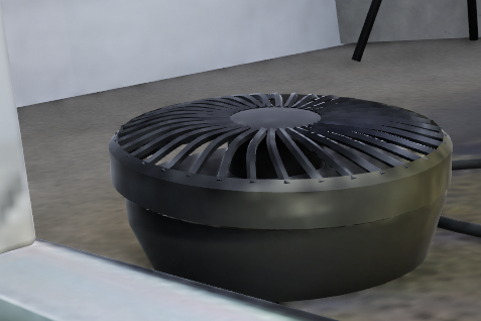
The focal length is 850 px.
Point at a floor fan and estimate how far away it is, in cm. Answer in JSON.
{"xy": [304, 183], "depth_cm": 42.9}
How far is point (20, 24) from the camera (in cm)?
167.6
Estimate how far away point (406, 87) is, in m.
1.24
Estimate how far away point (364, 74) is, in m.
1.47
